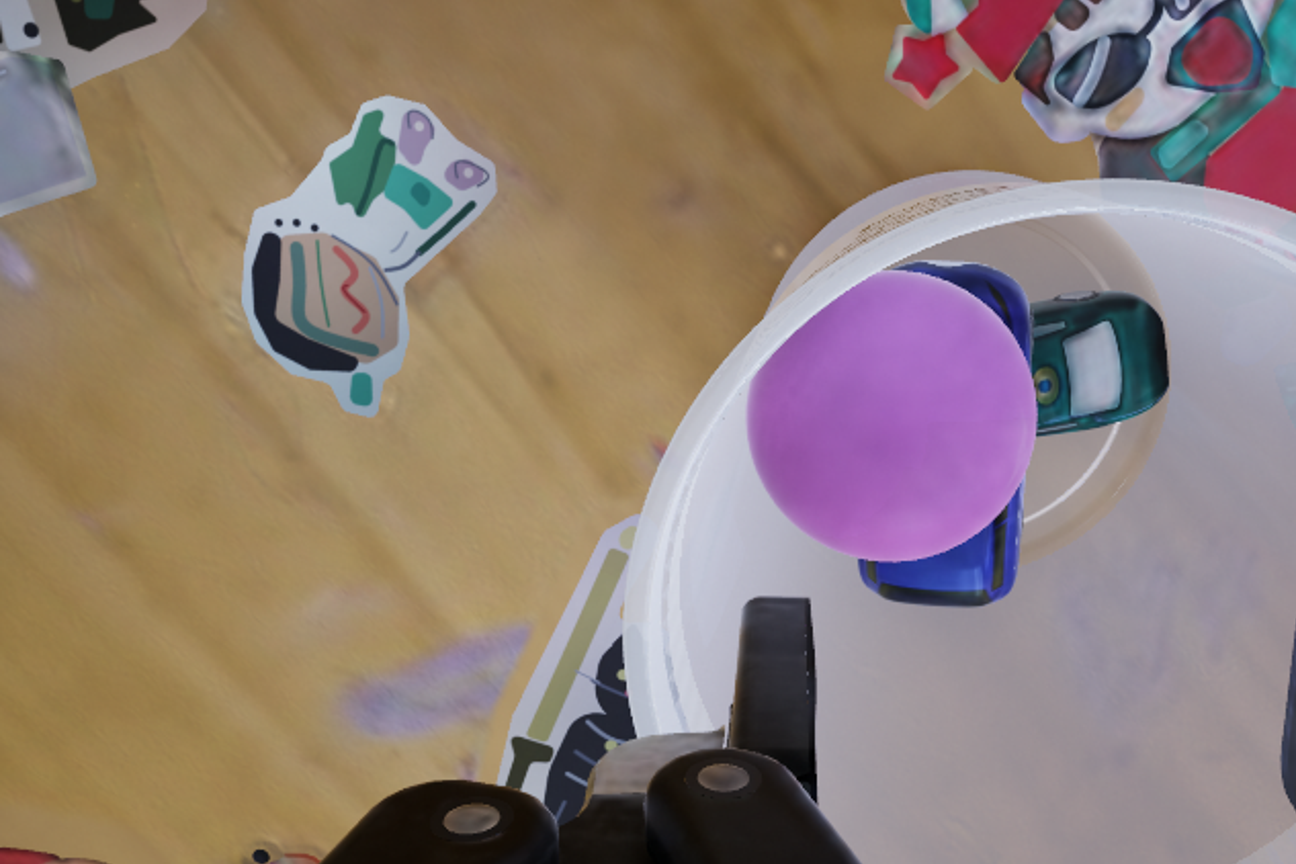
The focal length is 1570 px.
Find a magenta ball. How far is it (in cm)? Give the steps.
Pixel: (912, 467)
Edge pixels: (794, 525), (1000, 319)
Apparent size = √((1000 - 794)² + (525 - 319)²) = 291 px
Physical size ≈ 4.7 cm
Distance from the camera = focal length · physical size / apparent size = 1570 · 4.7 / 291 = 25.4 cm
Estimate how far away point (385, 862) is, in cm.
10.8
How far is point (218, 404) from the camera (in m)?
0.33
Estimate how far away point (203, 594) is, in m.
0.34
